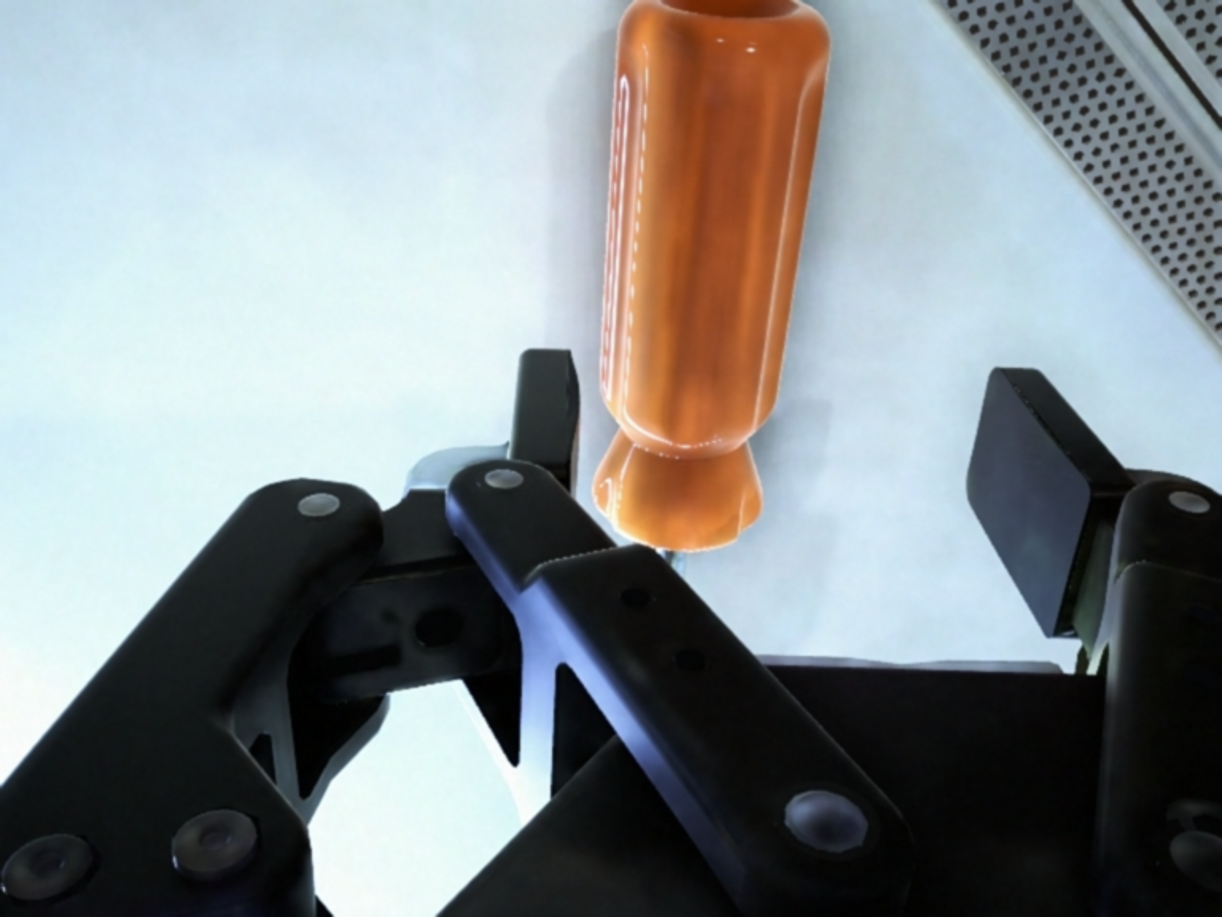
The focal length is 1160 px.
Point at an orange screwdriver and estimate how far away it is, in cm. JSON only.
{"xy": [675, 191], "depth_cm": 16.4}
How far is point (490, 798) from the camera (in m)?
0.279
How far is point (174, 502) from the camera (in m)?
0.243
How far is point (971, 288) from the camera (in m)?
0.198
